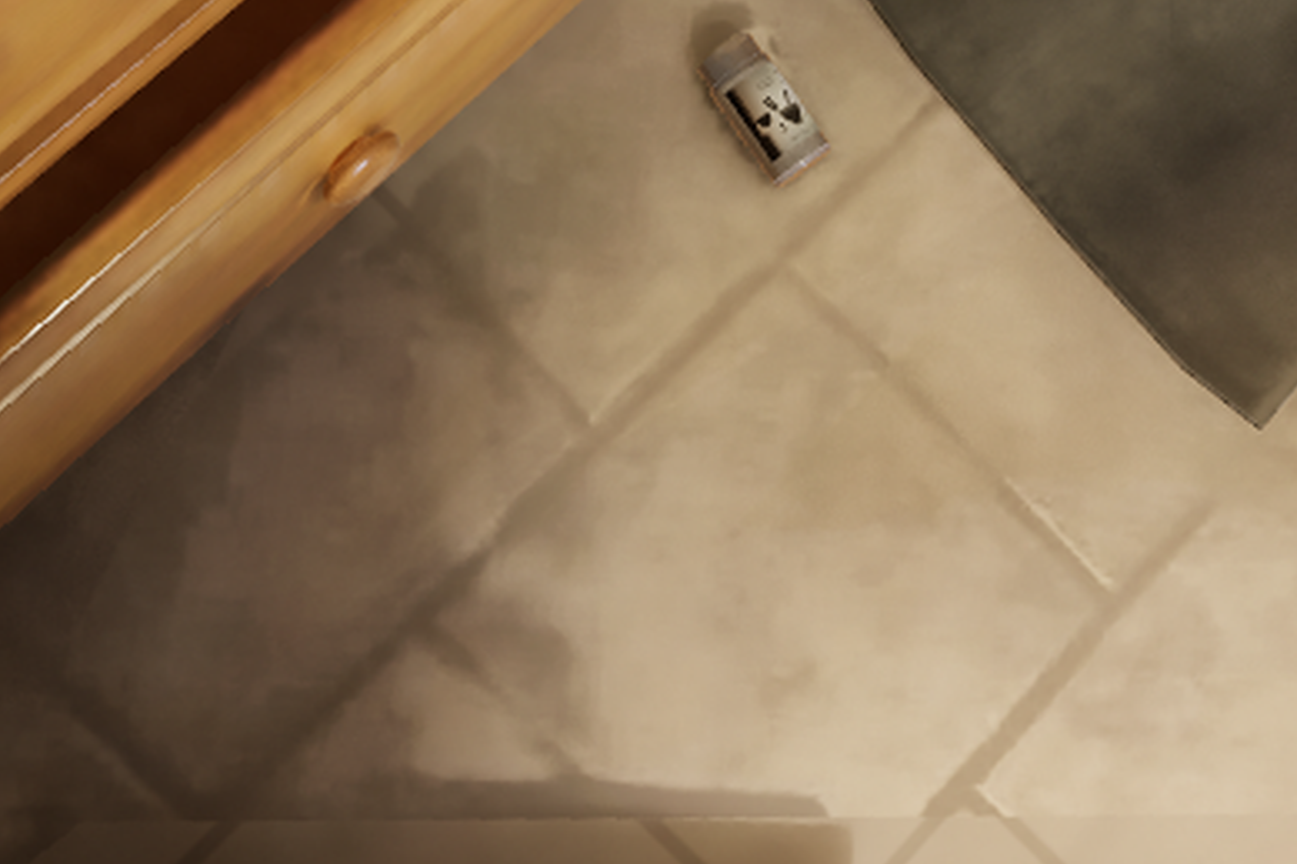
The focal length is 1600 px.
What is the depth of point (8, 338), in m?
0.578
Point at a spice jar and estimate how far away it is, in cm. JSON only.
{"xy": [785, 131], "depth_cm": 96.6}
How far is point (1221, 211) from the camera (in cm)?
105.7
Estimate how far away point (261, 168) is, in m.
0.627
